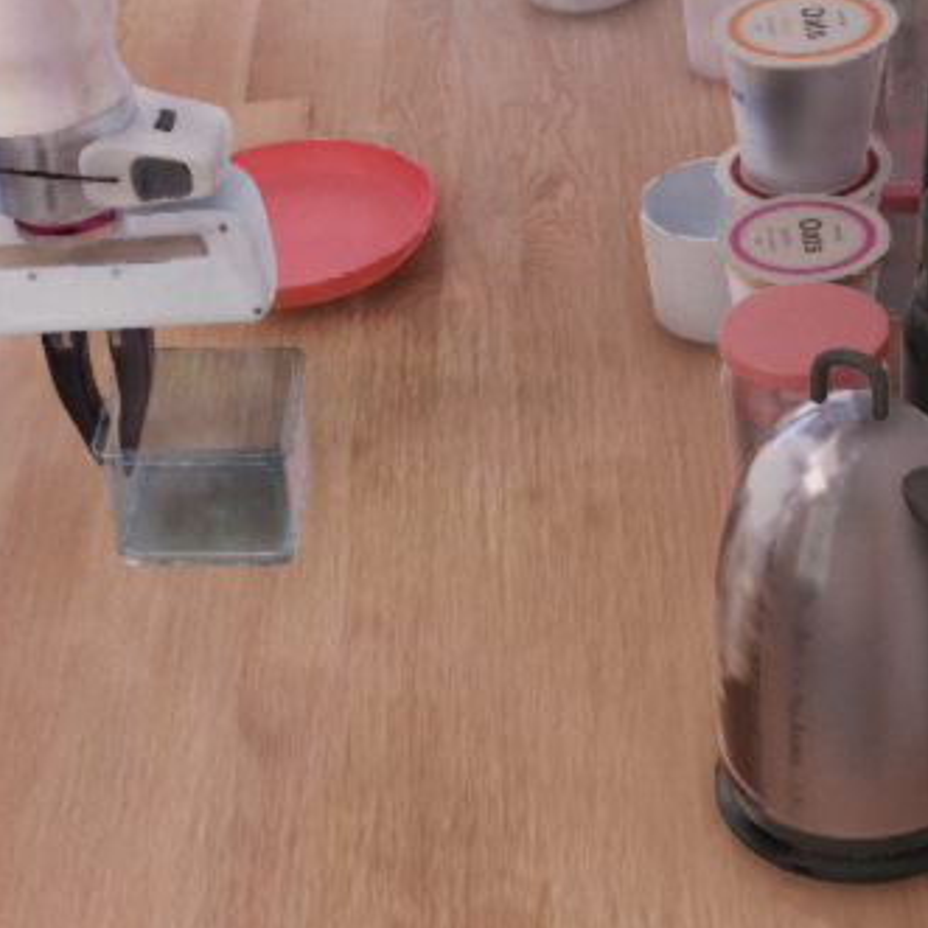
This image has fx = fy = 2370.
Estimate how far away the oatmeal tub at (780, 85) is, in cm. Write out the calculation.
Physical size ≈ 7.6 cm
Edges: (729, 94), (880, 83)
Size in pixels = √((880 − 729)² + (94 − 83)²) = 151 px
Distance = focal length × physical size ÷ size in pixels = 2370 × 7.6 ÷ 151 = 119.3 cm
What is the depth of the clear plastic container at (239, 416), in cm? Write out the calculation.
Physical size ≈ 12.7 cm
Edges: (201, 347), (201, 565)
Size in pixels = 565 − 347 = 218 px
Distance = focal length × physical size ÷ size in pixels = 2370 × 12.7 ÷ 218 = 138.1 cm
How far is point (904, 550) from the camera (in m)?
0.966
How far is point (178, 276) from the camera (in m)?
1.220
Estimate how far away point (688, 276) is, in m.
1.390
